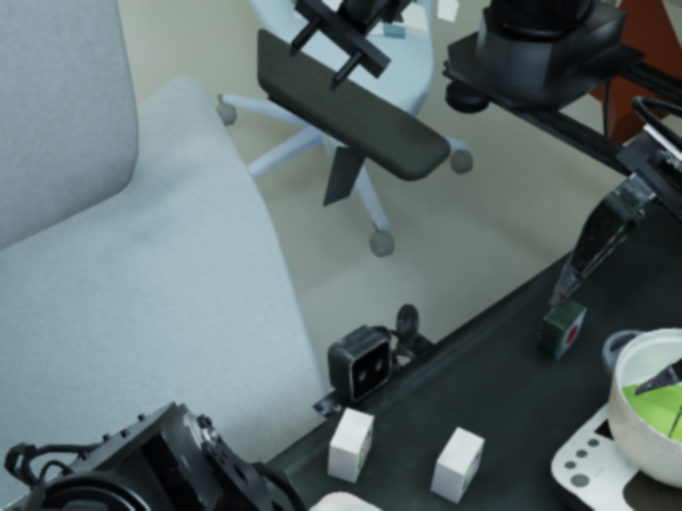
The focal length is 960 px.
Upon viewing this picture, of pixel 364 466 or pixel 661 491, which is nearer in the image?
pixel 661 491

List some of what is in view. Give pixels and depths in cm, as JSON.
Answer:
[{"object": "white sushi slice", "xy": [352, 433], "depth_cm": 69.6}, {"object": "green sushi slice", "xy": [570, 318], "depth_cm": 79.6}]

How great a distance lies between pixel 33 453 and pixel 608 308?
631 millimetres

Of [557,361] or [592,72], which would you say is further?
[592,72]

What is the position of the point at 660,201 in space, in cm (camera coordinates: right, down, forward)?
(20.0, -3.4, 59.8)

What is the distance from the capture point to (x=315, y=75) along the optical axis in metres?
1.272

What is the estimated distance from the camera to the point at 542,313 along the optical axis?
0.854 meters

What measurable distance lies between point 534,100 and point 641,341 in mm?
425

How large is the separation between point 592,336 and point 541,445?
0.444 feet

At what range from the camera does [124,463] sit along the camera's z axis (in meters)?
0.313

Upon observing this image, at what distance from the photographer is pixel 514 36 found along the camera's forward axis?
105.3 centimetres

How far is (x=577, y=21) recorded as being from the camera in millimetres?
1023

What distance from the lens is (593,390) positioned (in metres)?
0.789

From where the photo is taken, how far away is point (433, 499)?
0.702 meters

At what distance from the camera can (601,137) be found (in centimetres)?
103.3

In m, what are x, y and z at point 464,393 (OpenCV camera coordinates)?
(0.101, 0.112, 0.780)

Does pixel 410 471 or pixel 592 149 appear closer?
pixel 410 471

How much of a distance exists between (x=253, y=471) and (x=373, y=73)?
51.6 centimetres
